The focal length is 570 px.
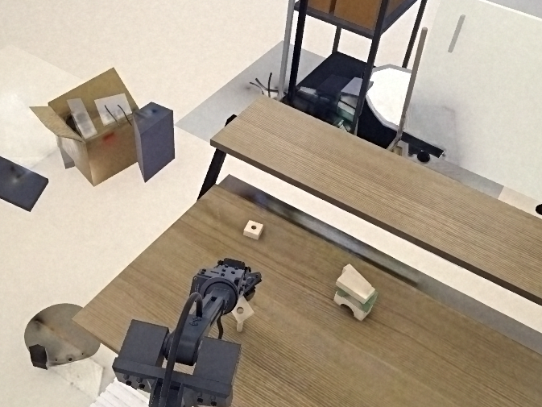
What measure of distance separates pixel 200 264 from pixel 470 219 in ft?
1.600

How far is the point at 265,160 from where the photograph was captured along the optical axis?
3.482 feet

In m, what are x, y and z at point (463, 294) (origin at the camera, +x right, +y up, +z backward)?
(0.355, -0.168, -1.063)

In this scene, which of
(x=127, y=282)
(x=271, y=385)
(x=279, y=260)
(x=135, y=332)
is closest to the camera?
(x=135, y=332)

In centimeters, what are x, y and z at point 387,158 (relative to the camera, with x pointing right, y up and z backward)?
(22.3, 8.6, -109.8)

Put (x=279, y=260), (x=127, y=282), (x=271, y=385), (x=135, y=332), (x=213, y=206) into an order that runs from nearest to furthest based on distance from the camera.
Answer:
(x=135, y=332)
(x=271, y=385)
(x=127, y=282)
(x=279, y=260)
(x=213, y=206)

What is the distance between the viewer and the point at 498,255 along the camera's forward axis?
37.51 inches

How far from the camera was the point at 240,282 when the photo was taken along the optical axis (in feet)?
2.446

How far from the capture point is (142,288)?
1002 mm

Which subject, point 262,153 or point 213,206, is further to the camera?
point 213,206

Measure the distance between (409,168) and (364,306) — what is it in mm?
283

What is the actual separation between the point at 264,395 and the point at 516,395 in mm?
407

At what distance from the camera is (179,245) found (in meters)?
1.077

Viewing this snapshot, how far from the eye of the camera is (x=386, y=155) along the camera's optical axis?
110.4cm

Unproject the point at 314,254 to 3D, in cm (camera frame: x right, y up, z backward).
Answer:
(8.3, -9.7, -109.3)

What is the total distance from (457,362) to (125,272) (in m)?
0.594

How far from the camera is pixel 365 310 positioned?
97.6 cm

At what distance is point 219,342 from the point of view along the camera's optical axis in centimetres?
50.5

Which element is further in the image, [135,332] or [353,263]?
[353,263]

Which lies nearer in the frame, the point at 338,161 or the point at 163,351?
the point at 163,351

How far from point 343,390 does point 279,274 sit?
0.241 meters

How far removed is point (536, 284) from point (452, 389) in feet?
0.707

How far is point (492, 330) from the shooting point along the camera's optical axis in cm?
101.0
